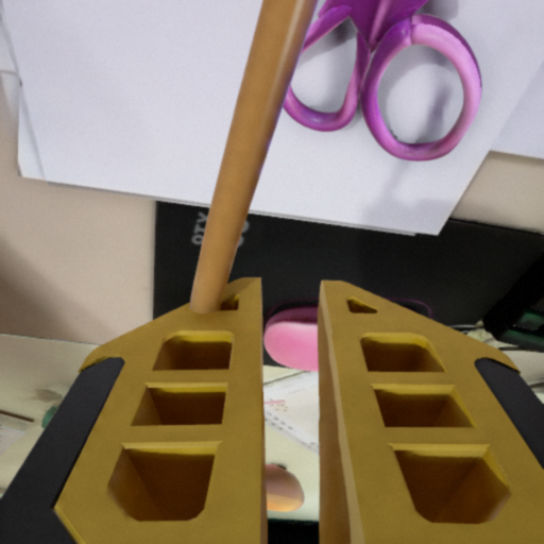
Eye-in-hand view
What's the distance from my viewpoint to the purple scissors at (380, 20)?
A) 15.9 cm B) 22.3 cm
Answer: A
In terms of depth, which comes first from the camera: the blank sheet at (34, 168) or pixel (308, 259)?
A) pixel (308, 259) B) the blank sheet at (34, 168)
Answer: B
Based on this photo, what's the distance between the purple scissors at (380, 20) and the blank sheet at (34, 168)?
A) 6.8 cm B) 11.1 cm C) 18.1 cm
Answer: C
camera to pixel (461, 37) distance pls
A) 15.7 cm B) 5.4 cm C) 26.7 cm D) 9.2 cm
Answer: A
